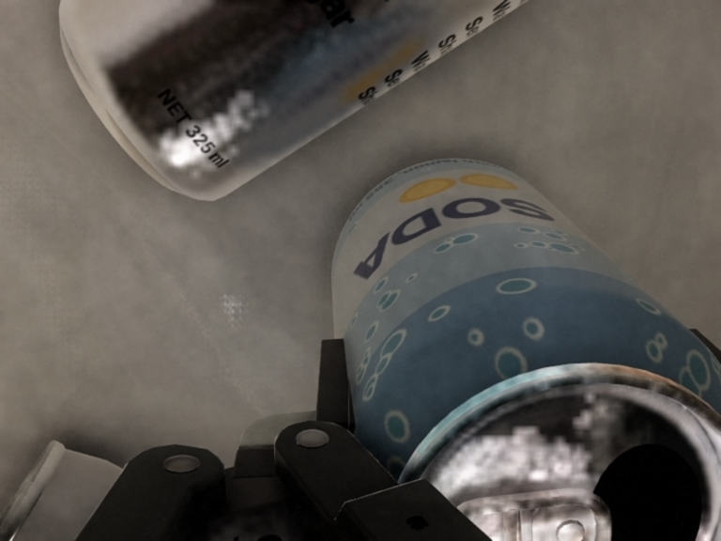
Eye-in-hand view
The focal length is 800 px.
Report the depth value at the spot at pixel (x=661, y=408).
Answer: 11.4 cm
What's the depth to the spot at pixel (x=585, y=106)?
Answer: 22.5 cm
what is distance of the spot at pixel (x=416, y=108) to the camera
Answer: 22.2 cm
Answer this for the image: the spot at pixel (x=290, y=475) closer to the camera than the spot at pixel (x=512, y=193)?
Answer: Yes
Along the viewing direction, how far away is the spot at pixel (x=112, y=538)?
Answer: 9.3 cm
What distance is the spot at pixel (x=475, y=340) from the camera at?
Answer: 11.6 cm
Checking: how far is the spot at pixel (x=585, y=106) from the spot at pixel (x=416, y=108)?
Answer: 4.8 cm
